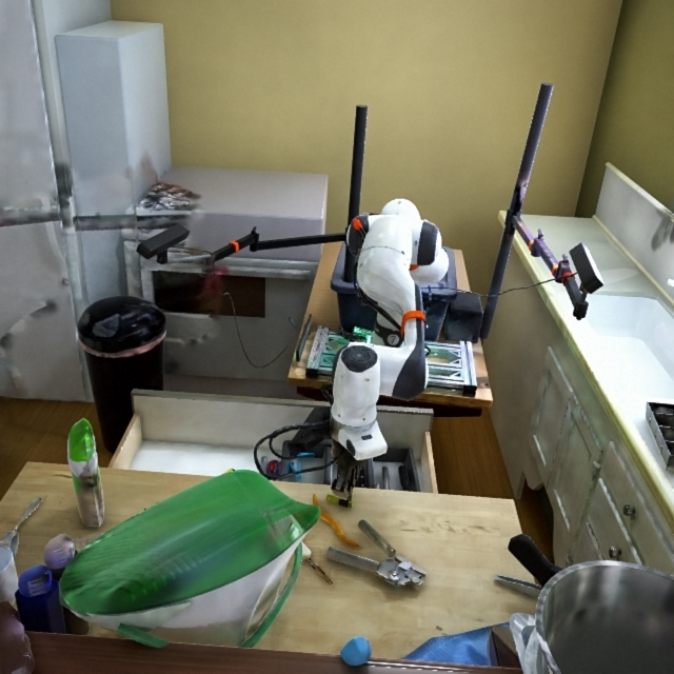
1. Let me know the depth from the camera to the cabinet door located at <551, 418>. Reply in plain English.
Maybe 2.45 m.
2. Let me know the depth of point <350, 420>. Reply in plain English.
Maybe 1.31 m.
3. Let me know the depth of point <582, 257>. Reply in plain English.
Maybe 1.47 m.
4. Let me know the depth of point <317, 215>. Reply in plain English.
Maybe 2.87 m.
